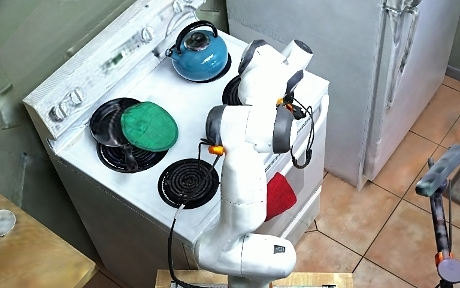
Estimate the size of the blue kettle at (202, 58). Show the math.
True size ~ 19.9 cm
Edges: (182, 30), (215, 76)
Size in pixels = sqrt((215 - 182)**2 + (76 - 30)**2) = 57 px
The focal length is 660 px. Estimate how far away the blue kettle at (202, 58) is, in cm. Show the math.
Depth = focal length * true size / size in pixels = 660 * 19.9 / 57 = 230.4 cm
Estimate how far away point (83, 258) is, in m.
1.93
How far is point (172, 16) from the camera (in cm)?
228.8
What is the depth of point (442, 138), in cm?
318.6
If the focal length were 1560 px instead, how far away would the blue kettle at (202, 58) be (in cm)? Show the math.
Depth = focal length * true size / size in pixels = 1560 * 19.9 / 57 = 544.6 cm
